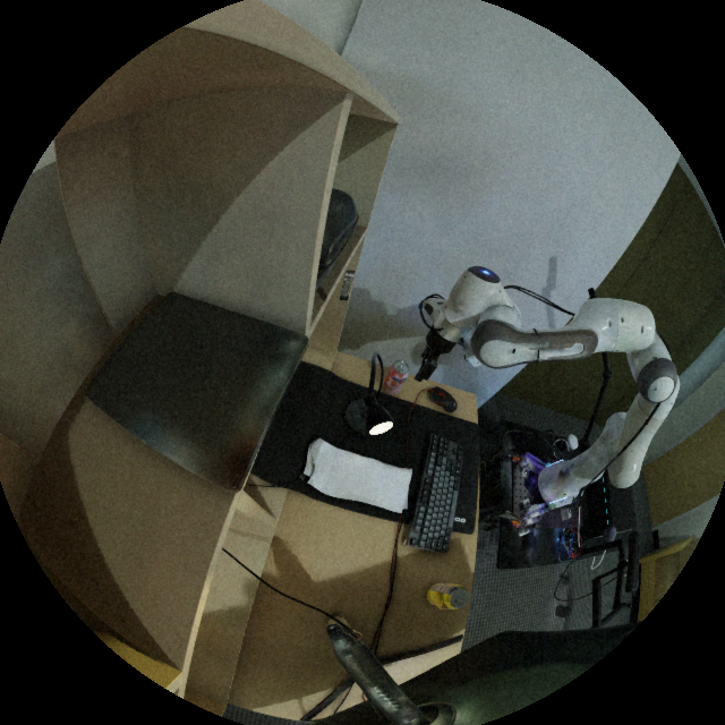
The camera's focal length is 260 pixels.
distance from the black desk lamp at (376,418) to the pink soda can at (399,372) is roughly 54.0cm
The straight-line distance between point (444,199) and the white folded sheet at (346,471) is 94.4cm.
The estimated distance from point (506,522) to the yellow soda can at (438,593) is 38.4cm.
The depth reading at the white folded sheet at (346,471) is 67.2cm.
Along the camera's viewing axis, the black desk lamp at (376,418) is 27.4cm out.
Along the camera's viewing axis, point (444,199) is 78.1cm out.
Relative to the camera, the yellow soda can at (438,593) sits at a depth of 45.9cm.
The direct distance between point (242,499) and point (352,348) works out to 122.7cm.
